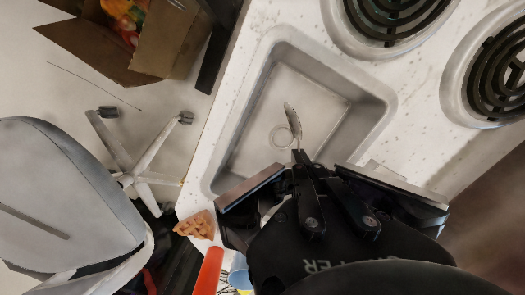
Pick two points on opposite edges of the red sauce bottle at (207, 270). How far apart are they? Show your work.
Actual span ≈ 3.3 cm
Edge pixels: (200, 268), (219, 275)
Span in pixels = sqrt((219 - 200)^2 + (275 - 268)^2) = 20 px
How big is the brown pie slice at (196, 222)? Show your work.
Actual span ≈ 5.9 cm
Edge pixels: (182, 219), (216, 227)
Span in pixels = sqrt((216 - 182)^2 + (227 - 219)^2) = 35 px
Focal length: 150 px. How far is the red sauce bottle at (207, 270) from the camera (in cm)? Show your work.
Depth = focal length * actual span / span in pixels = 150 * 3.3 / 20 = 24.8 cm
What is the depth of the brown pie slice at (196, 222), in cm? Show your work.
Depth = focal length * actual span / span in pixels = 150 * 5.9 / 35 = 25.3 cm
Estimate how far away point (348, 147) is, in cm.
22.2
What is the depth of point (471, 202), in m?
0.220
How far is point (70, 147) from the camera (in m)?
0.345
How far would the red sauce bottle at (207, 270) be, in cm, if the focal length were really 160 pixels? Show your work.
Depth = focal length * actual span / span in pixels = 160 * 3.3 / 20 = 26.4 cm
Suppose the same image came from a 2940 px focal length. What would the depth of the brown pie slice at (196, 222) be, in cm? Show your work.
Depth = focal length * actual span / span in pixels = 2940 * 5.9 / 35 = 495.6 cm
